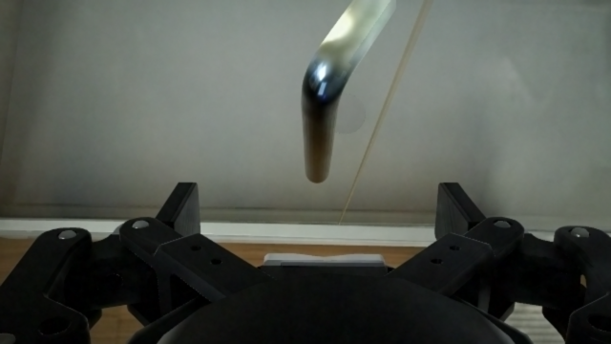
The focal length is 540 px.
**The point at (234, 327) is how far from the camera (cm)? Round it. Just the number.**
7

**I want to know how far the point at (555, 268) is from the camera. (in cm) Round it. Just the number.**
15

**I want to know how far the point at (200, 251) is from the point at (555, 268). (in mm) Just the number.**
94

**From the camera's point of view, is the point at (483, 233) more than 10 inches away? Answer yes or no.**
no

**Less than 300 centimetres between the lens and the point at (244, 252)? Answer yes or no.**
yes

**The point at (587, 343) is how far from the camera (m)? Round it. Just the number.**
0.10

